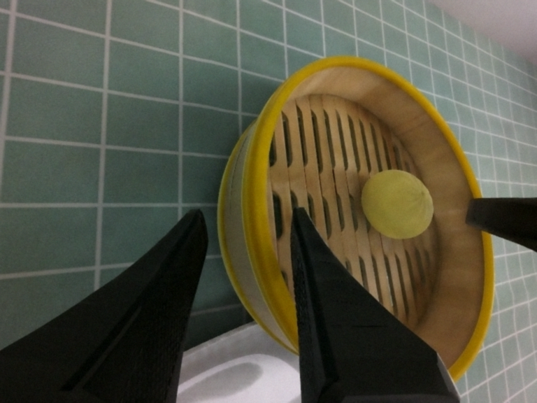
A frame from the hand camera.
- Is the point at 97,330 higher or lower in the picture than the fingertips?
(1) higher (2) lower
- 2
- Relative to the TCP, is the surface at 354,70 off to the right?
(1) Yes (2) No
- 1
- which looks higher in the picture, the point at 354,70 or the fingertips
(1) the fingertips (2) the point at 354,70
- 2
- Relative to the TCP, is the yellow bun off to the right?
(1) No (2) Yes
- 2
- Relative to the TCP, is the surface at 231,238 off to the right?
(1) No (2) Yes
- 1
